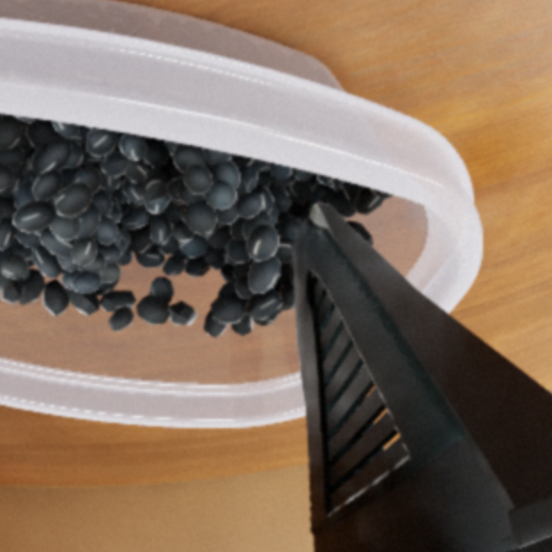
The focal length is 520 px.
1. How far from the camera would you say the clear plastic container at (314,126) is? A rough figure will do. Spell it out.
eight centimetres
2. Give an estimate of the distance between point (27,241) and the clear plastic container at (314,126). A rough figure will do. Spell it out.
eleven centimetres
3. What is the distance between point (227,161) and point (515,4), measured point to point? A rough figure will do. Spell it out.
eleven centimetres
